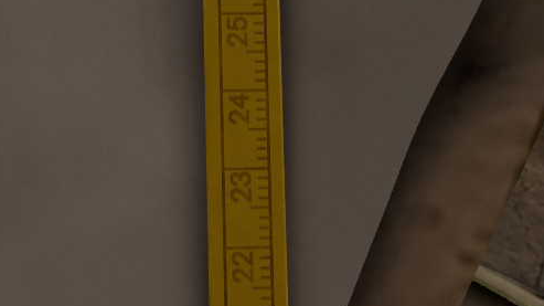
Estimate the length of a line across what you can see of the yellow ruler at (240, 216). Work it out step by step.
Actual span: about 2.5 cm
Opposite edges: (207, 217), (285, 215)
Apparent span = sqrt((285 - 207)^2 + (217 - 215)^2) = 78 px
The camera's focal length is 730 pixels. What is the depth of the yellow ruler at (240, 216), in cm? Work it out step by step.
Depth = focal length * actual span / apparent span = 730 * 2.5 / 78 = 23.4 cm
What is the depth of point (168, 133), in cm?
24.9
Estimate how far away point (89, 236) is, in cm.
24.2
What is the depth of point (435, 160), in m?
0.255
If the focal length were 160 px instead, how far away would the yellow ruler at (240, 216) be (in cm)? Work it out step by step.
Depth = focal length * actual span / apparent span = 160 * 2.5 / 78 = 5.1 cm
